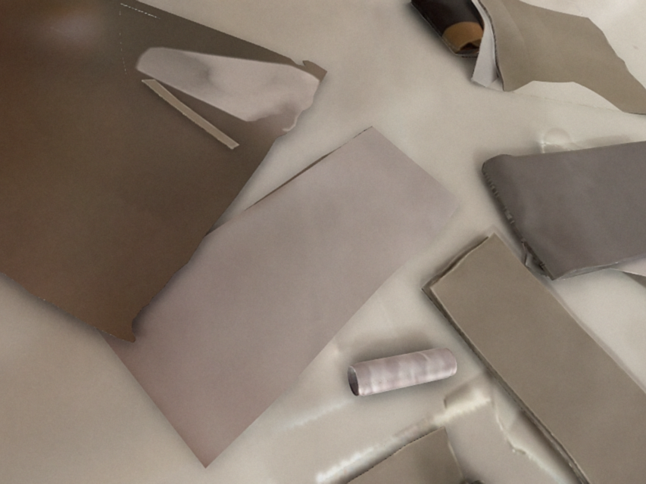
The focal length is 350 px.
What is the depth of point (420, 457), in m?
0.16
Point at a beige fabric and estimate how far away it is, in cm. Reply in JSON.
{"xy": [538, 57], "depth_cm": 37.0}
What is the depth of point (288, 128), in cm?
23.8
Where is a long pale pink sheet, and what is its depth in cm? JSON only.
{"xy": [229, 365], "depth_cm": 16.4}
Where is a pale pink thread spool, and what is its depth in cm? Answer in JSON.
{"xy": [382, 380], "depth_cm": 16.5}
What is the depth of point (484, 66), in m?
0.33
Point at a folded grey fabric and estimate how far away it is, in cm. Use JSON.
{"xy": [563, 230], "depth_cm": 24.0}
